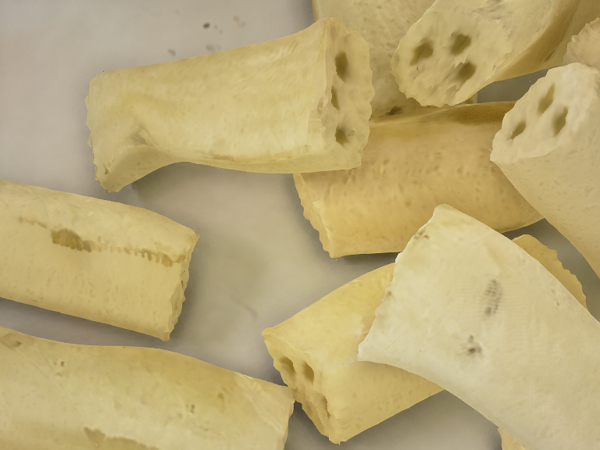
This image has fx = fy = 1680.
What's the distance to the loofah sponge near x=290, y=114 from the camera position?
29.2 inches from the camera.

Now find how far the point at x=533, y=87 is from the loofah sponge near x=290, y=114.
Around 4.4 inches, point to point.

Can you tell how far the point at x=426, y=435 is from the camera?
Its depth is about 31.2 inches.

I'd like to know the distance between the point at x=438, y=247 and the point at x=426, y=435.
That's roughly 4.7 inches.

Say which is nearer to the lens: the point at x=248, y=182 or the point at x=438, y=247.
The point at x=438, y=247.

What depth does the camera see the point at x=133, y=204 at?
Its depth is about 32.8 inches.

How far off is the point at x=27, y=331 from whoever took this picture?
It's 31.5 inches away.

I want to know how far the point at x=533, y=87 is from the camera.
29.7 inches or so.

